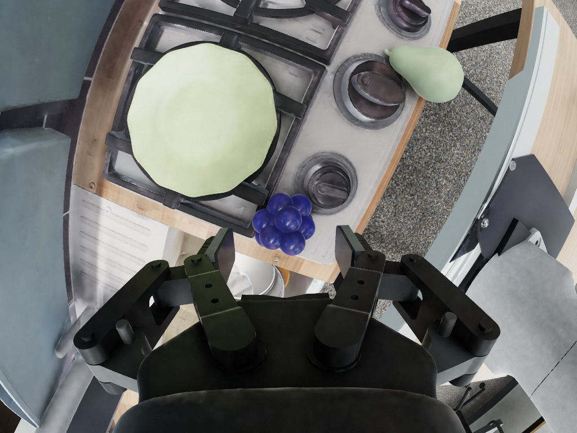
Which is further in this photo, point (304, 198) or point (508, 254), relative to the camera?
point (508, 254)

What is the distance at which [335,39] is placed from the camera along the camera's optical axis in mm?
145

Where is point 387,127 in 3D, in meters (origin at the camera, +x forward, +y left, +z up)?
(0.179, -0.076, 0.068)

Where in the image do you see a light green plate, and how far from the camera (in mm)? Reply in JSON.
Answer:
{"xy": [178, 127], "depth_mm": 149}

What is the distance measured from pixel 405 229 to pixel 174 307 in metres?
0.86

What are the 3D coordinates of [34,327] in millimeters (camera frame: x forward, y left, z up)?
(111, 189, -83)

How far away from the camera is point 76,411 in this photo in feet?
0.67

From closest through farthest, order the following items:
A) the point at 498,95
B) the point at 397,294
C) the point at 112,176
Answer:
the point at 397,294 < the point at 112,176 < the point at 498,95

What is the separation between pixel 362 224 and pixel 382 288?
0.12 metres

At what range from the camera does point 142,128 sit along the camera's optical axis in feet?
0.47

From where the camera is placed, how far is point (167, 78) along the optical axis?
0.13 meters

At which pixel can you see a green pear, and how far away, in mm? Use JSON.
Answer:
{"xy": [440, 76], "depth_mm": 129}

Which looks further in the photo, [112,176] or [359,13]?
[112,176]

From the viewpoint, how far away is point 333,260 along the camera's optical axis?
0.711ft

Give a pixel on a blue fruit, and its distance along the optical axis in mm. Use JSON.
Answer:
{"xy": [284, 211], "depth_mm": 161}

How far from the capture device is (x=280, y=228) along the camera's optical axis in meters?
0.16

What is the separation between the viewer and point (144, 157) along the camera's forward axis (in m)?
0.15

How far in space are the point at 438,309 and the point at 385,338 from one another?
0.094 ft

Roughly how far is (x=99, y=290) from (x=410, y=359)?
1.009ft

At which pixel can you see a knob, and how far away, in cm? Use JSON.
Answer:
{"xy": [365, 98], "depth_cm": 15.9}

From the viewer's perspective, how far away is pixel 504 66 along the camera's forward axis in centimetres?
61.9
